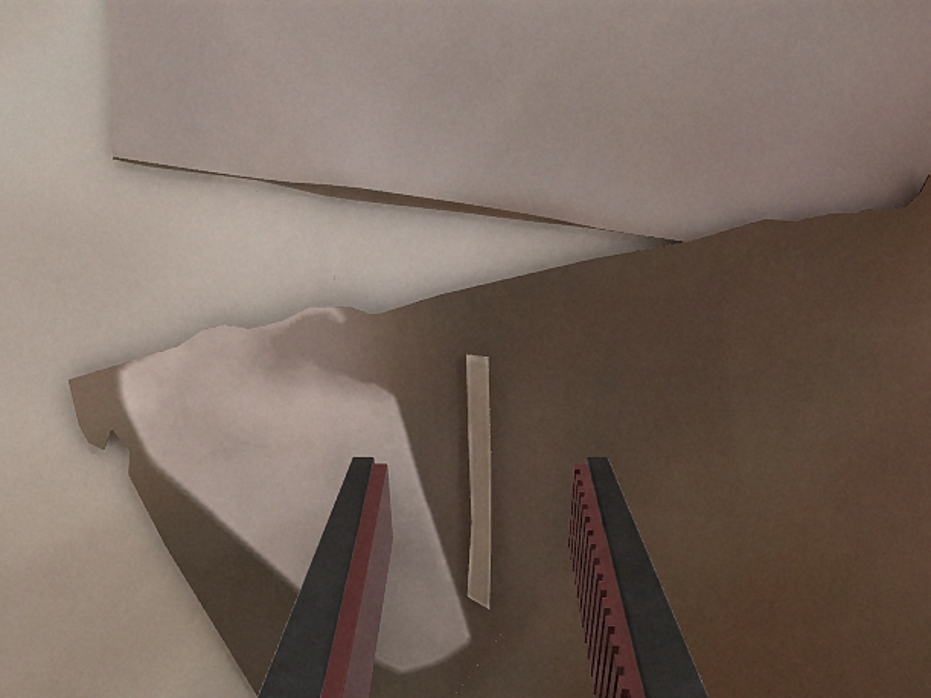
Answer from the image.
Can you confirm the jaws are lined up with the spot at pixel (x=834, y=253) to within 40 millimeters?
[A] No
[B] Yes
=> [A]
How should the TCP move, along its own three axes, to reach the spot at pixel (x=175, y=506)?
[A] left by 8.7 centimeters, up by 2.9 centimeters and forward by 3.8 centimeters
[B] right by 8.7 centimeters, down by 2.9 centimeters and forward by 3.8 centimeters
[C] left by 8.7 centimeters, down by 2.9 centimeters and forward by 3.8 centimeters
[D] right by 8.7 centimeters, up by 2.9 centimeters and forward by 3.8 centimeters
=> [C]
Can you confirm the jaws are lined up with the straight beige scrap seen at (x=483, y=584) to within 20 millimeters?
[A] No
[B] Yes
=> [A]
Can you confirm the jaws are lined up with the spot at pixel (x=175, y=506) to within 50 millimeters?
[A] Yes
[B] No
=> [B]
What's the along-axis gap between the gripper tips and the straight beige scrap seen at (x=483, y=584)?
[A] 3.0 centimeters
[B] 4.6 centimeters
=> [A]
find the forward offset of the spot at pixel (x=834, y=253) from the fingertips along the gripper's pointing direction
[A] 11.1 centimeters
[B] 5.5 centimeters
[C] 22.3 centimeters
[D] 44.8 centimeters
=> [B]
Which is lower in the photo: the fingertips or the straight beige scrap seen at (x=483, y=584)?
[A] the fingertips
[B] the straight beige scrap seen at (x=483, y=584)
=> [B]
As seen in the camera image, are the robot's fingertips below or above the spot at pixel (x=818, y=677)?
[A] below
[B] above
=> [B]
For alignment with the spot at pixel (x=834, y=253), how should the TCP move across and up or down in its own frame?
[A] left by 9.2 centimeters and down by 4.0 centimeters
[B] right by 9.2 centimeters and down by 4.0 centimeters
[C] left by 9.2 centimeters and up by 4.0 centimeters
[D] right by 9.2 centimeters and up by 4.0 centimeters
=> [D]
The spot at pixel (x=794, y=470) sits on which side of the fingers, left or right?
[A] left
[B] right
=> [B]
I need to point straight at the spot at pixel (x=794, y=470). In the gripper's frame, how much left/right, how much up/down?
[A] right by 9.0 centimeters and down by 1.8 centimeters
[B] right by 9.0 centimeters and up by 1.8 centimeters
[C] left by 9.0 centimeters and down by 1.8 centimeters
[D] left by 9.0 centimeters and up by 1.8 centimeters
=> [A]
